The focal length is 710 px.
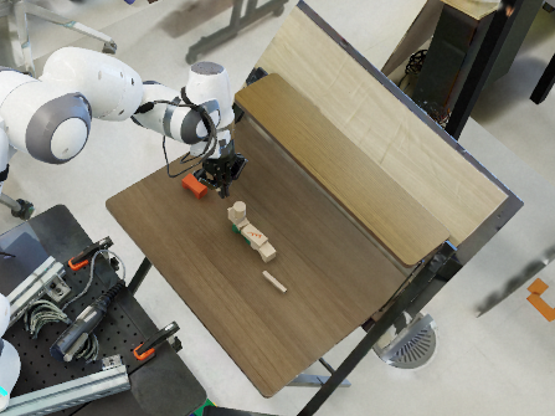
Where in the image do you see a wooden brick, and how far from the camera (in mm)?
[255,240], 1671 mm

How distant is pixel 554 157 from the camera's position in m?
2.88

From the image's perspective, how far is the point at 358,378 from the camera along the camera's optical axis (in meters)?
2.29

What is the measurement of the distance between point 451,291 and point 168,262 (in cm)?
121.1

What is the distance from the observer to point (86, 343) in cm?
150.6

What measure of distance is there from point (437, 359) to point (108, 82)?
1.60m

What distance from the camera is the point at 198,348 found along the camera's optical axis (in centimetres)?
229.5

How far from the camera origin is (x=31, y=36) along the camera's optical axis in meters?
2.98

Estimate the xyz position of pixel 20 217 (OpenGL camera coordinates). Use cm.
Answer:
(-89.0, -3.4, -245.5)

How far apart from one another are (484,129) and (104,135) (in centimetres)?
153.3

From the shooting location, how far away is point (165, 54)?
2994 mm

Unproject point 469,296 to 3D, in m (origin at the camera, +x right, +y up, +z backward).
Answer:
(0.673, -0.308, -2.496)

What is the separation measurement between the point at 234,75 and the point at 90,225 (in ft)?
2.98

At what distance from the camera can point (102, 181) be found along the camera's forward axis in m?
2.61

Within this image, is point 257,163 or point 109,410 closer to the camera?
point 109,410

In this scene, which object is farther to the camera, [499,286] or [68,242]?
[499,286]

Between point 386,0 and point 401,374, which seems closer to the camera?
point 401,374

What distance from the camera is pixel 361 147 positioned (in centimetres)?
174.6
